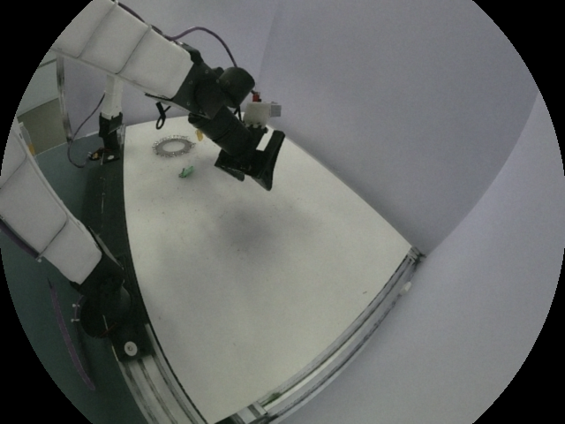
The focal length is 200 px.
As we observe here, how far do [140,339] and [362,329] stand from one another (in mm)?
415

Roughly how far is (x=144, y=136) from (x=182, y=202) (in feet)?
1.56

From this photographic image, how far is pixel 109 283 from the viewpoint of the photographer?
0.16 meters

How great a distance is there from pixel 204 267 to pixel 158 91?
12.04 inches

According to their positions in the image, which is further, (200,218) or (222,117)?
(200,218)

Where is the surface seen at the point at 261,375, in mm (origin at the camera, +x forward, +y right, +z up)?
(231, -32, -256)

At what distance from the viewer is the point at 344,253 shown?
46.2 cm

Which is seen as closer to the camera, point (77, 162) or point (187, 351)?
point (187, 351)

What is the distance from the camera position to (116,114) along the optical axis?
0.43 meters

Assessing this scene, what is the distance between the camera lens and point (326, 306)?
349 mm

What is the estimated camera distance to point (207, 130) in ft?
0.85

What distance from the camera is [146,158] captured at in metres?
0.53

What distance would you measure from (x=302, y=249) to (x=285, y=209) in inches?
5.07

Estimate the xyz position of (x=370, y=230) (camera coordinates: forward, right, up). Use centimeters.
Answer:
(55.0, 26.5, -5.7)

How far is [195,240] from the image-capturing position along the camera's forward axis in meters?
0.38

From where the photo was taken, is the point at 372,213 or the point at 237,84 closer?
the point at 237,84

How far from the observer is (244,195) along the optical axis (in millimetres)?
522
